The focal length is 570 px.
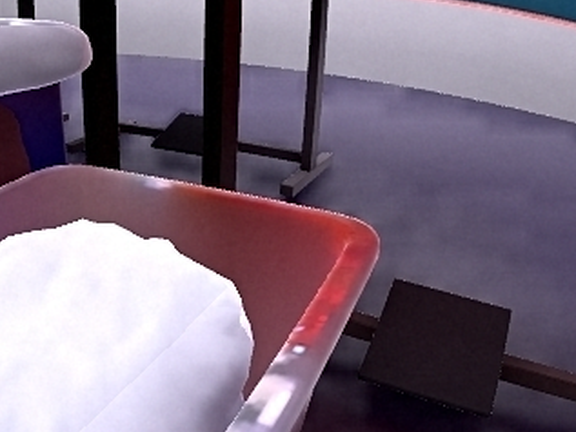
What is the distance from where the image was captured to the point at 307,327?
0.340 metres

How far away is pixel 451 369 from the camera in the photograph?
0.904 metres

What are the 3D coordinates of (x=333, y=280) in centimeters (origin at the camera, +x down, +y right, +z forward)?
(4.5, 3.2, 39.7)

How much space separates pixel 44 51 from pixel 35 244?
0.179 metres

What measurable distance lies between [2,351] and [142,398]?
8.4cm

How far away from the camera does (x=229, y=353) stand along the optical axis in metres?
0.391

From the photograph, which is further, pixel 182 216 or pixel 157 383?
pixel 182 216

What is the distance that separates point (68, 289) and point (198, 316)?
0.096 meters

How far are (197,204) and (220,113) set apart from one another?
1.441ft

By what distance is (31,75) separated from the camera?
44.3cm

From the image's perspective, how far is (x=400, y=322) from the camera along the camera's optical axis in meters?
0.982

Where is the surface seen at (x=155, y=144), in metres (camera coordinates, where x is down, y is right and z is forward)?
(-0.265, -0.476, 2.014)

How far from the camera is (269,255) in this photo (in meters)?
0.524

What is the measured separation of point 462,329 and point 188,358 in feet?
2.392

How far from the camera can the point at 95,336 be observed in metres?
0.302

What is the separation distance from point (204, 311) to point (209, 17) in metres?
0.633

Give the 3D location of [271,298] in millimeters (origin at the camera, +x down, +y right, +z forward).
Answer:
(78, -15, 536)

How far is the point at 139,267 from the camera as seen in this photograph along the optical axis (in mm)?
376

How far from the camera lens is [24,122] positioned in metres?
0.587
